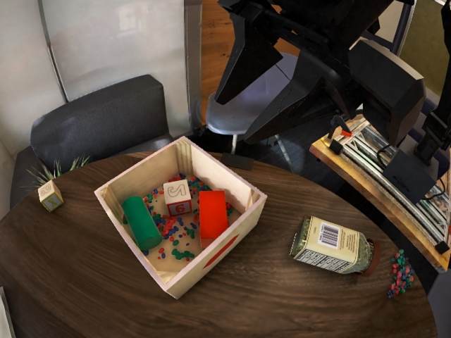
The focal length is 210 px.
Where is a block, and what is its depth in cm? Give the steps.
Location: (178, 191)
Opposite edges: (174, 181), (181, 214)
Span in pixels = √((181 - 174)² + (214 - 181)²) = 34 px
Physical span ≈ 4.1 cm
Depth = focal length × physical span / span in pixels = 210 × 4.1 / 34 = 25.3 cm
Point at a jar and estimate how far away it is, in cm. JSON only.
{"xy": [307, 241], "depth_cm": 19.2}
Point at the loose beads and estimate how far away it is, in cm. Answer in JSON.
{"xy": [168, 227], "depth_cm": 23.0}
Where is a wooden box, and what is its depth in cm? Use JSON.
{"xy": [170, 275], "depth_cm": 14.5}
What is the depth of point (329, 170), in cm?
179.6
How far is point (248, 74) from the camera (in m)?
0.163
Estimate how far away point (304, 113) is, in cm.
12.9
